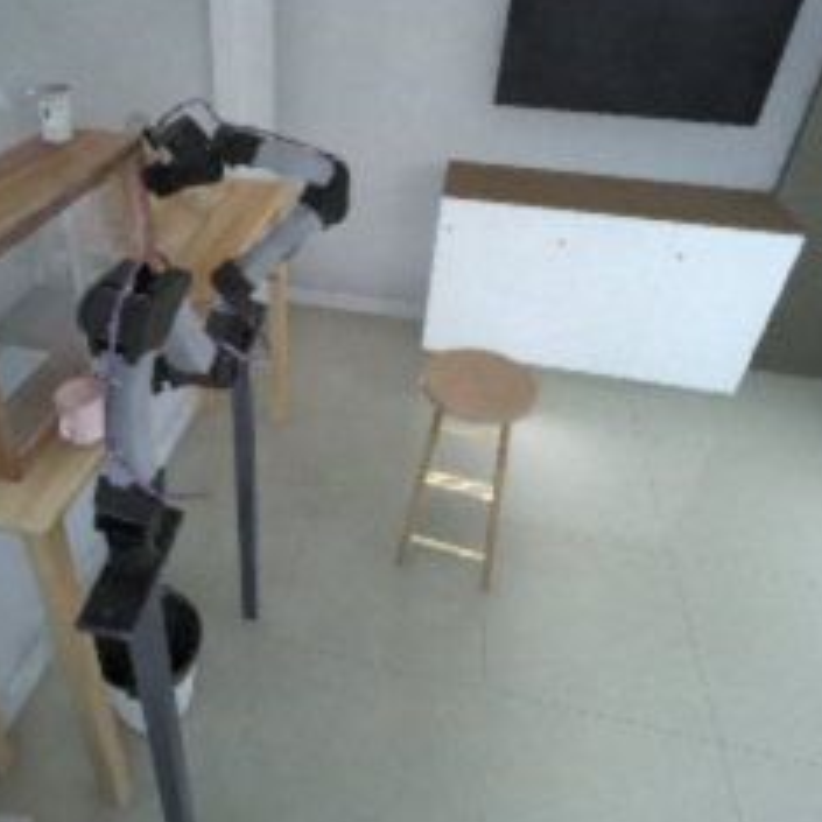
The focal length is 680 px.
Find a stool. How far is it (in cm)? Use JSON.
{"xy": [494, 386], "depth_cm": 188.5}
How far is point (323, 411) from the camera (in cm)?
282.3
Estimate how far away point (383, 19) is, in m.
2.76
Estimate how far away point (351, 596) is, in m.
2.09
